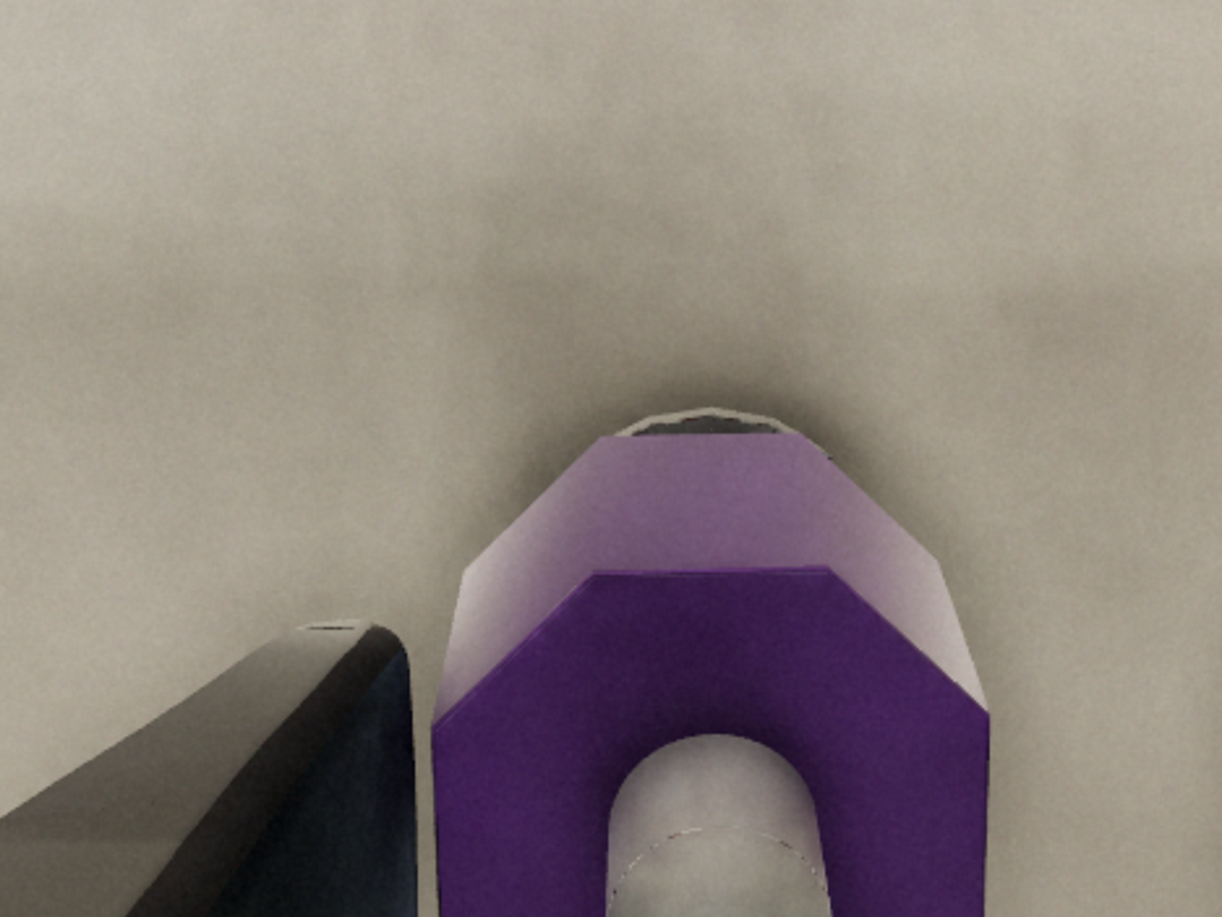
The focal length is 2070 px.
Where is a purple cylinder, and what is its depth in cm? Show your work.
Position in the image: (797, 758)
Edges: (430, 726), (988, 726)
Apparent span = 988 - 430 = 558 px
Physical span: about 2.4 cm
Depth = focal length * physical span / apparent span = 2070 * 2.4 / 558 = 8.9 cm
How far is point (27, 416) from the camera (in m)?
0.114
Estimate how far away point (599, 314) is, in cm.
11.4
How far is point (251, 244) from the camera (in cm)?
11.2
